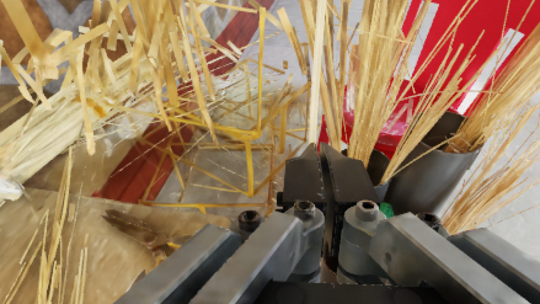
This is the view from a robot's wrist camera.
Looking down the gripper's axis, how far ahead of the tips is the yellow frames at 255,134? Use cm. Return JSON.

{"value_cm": 32.8}

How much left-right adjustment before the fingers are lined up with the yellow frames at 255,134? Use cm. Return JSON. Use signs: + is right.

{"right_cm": -7.8}

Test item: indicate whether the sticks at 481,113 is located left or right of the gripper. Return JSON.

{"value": "right"}

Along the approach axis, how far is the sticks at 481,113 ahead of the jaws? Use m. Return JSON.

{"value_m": 0.287}

